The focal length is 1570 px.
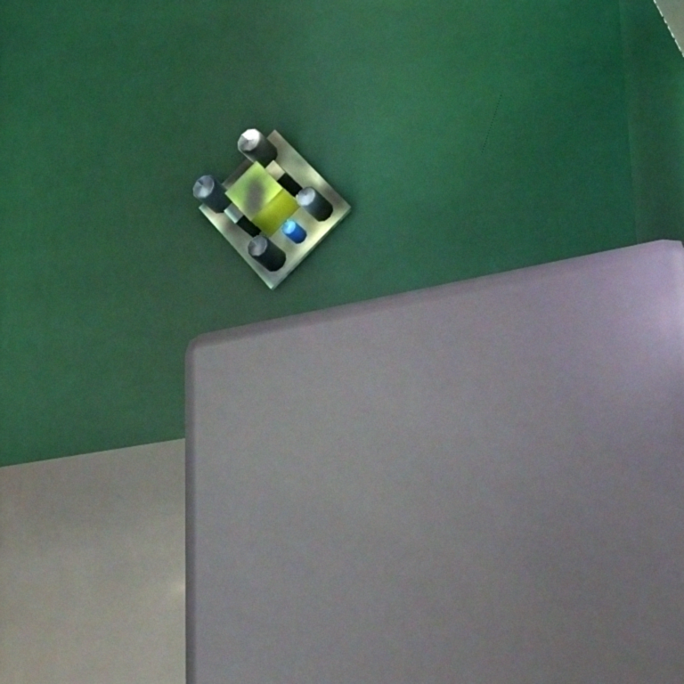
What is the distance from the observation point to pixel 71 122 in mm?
658

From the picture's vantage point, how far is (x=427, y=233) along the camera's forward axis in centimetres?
56.0

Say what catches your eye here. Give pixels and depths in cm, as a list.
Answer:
- circuit board (286, 223): 57.4 cm

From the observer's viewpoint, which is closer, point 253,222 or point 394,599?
point 394,599

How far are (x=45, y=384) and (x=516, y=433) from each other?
339mm

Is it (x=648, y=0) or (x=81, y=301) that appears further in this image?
(x=81, y=301)

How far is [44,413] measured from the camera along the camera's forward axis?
61.0 cm

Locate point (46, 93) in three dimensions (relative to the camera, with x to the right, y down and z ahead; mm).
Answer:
(-126, -106, 671)

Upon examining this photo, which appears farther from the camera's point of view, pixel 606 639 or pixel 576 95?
pixel 576 95

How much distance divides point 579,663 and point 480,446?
0.048 m

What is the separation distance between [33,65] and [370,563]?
42.3 centimetres

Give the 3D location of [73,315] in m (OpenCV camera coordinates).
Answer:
(-0.106, -0.010, 0.621)

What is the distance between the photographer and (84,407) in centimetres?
60.2

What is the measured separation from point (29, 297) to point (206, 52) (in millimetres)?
122

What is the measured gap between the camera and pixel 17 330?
631 millimetres

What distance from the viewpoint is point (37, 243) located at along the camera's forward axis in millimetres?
643

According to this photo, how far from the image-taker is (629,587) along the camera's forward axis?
0.951 ft

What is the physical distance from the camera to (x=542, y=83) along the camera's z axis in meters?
0.560
